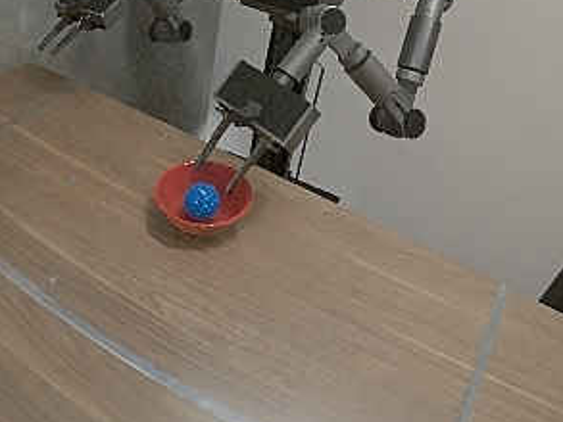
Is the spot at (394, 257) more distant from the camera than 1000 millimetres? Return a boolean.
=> false
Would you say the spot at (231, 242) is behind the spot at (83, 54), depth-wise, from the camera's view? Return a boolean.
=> false
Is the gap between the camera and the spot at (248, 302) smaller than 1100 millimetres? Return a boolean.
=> true
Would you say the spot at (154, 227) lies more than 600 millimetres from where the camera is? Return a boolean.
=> true
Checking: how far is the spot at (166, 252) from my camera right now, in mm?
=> 767 millimetres
